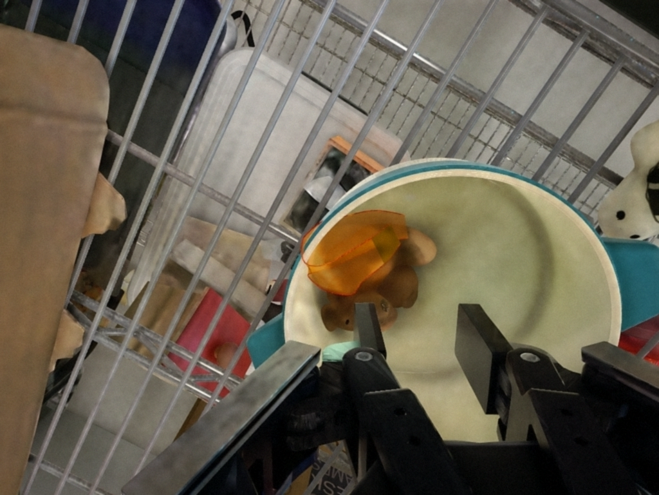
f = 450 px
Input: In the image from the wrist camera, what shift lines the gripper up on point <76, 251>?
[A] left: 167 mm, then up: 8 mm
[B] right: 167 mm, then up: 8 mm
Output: [A] left: 167 mm, then up: 8 mm
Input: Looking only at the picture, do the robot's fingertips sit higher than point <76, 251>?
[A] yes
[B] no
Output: [B] no
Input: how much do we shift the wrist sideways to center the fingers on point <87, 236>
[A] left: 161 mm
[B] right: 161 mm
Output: [A] left: 161 mm
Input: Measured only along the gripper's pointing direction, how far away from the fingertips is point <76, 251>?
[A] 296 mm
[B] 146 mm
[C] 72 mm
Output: [C] 72 mm
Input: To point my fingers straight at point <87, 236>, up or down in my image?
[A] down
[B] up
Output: [B] up
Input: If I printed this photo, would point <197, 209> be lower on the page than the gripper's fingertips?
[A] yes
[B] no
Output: [B] no
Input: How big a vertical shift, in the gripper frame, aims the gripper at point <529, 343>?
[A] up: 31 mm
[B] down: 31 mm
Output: [B] down: 31 mm
